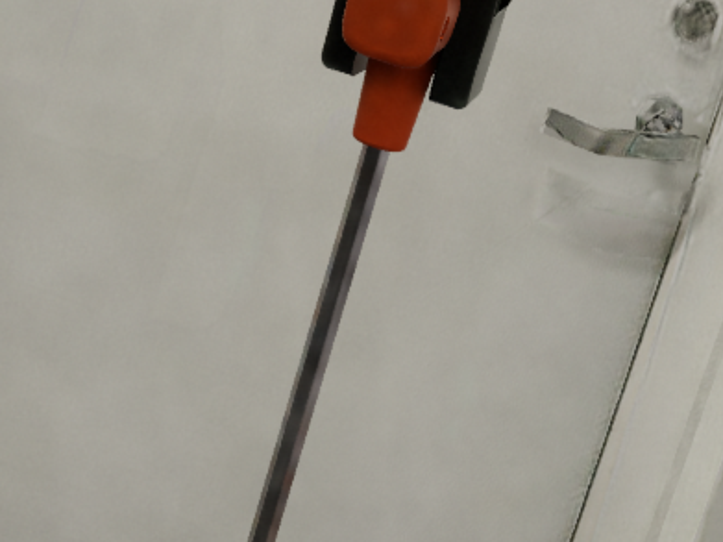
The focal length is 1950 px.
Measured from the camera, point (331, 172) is 152 cm away.
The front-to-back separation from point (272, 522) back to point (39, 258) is 103 cm.
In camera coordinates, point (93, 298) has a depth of 147 cm.
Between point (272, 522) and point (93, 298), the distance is 108 cm.
